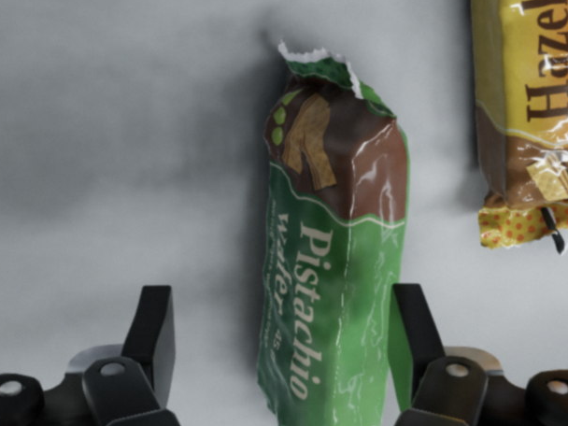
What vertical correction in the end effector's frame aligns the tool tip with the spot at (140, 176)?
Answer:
In the tool frame, the vertical correction needed to align with the spot at (140, 176) is 2.0 centimetres up.
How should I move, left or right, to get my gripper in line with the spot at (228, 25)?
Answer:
From what I can see, left.
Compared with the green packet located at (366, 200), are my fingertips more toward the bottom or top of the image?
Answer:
The fingertips are nearer the bottom of the image than the green packet located at (366, 200).
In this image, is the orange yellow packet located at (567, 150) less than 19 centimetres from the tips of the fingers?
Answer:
Yes
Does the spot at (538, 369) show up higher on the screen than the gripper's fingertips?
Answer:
No.
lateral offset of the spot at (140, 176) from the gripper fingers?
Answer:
4.2 centimetres left or so.
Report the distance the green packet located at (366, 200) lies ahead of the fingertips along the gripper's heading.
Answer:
The green packet located at (366, 200) is 0.9 centimetres ahead.
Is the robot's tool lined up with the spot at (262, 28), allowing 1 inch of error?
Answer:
No
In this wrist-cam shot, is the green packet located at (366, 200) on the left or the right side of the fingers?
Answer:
Hmm, right.
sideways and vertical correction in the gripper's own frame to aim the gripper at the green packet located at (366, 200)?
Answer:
In the end effector's frame, pointing the fingers straight at the green packet located at (366, 200) calls for a shift of 2.1 centimetres right and 2.7 centimetres up.
